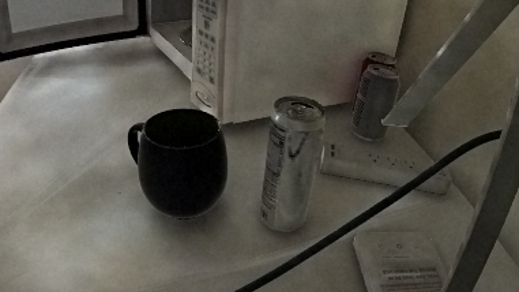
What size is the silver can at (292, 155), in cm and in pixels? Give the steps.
Actual size: about 15.9 cm
Edges: (282, 231), (301, 97)
Size in the image = sqrt((301 - 282)^2 + (231 - 97)^2) = 135 px
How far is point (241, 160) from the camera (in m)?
0.59
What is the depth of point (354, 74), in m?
0.72
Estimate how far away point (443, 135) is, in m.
0.65
